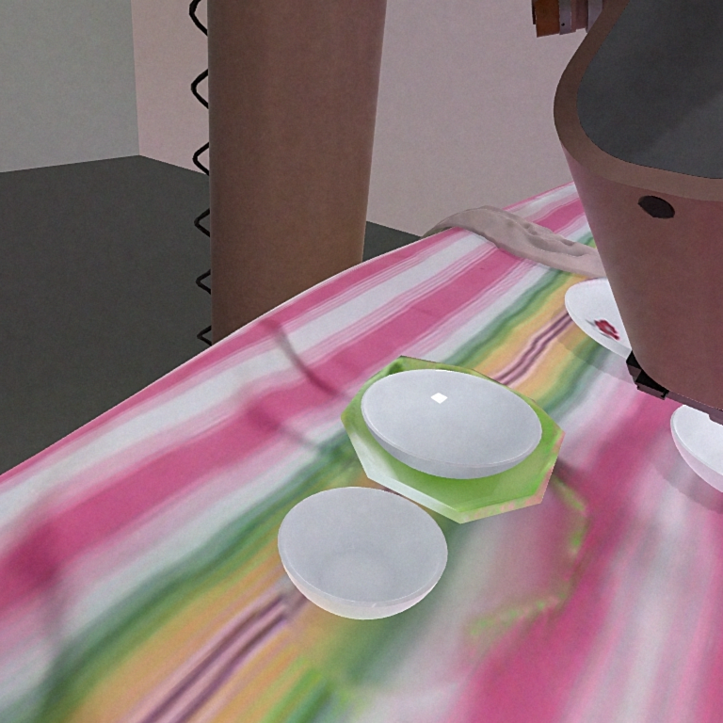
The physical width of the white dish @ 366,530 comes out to 0.055 m.
